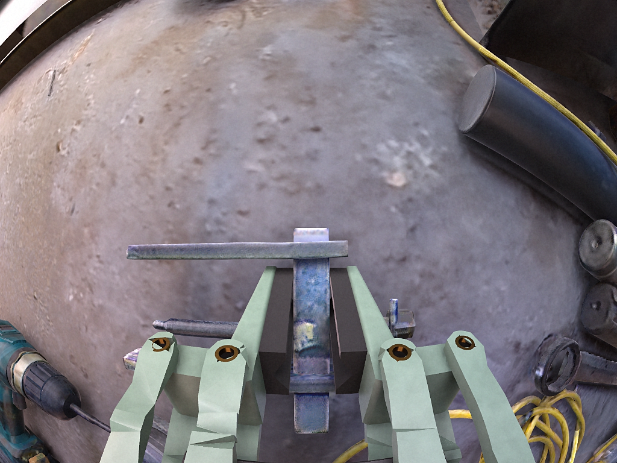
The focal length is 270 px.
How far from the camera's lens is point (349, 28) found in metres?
0.17

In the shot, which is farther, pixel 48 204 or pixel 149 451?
pixel 48 204

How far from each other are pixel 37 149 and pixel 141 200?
191 mm

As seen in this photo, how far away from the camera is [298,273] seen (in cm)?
11.1

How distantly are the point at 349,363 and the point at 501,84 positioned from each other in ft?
0.51

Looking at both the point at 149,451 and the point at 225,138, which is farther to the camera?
the point at 225,138

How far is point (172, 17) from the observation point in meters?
0.18

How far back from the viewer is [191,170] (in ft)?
0.51

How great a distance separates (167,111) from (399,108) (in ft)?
0.54

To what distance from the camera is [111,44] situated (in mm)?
178

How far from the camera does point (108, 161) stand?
160 mm

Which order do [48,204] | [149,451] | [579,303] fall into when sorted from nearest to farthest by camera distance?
[149,451]
[579,303]
[48,204]

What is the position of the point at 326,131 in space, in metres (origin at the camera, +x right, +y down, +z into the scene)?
(0.011, -0.062, 0.156)

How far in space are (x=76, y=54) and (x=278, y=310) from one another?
37.8cm

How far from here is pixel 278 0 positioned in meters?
0.17

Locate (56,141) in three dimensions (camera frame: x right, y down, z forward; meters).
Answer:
(-0.249, -0.089, 0.167)

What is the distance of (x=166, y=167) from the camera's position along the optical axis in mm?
157
